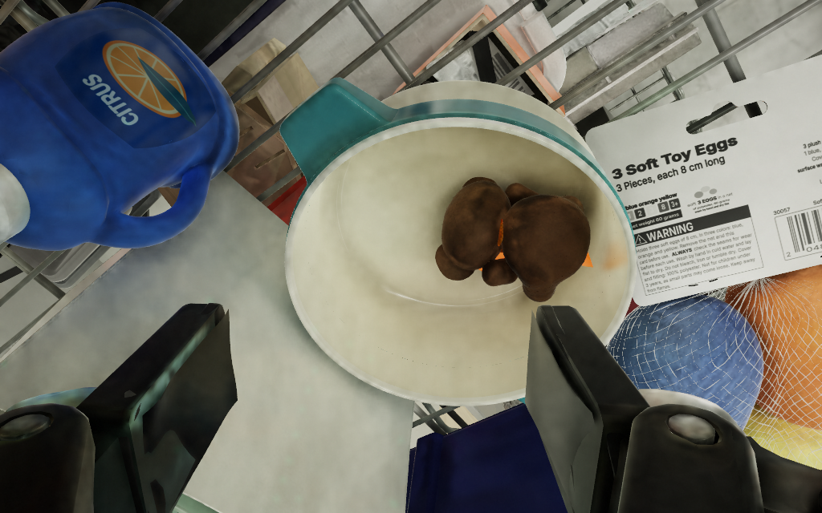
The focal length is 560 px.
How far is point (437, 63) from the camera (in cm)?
22.0
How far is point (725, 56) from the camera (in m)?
0.21
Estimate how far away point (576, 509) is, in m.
0.08
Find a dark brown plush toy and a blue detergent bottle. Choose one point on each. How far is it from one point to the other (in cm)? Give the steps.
Dark brown plush toy: pixel (544, 250), depth ≈ 21.6 cm
Blue detergent bottle: pixel (107, 82), depth ≈ 17.2 cm
Gap across the image ≈ 15.3 cm
Depth gap = 21.6 − 17.2 = 4.4 cm
Total distance = √(gap across the image² + depth gap²) = √(15.3² + 4.4²) = 15.9 cm
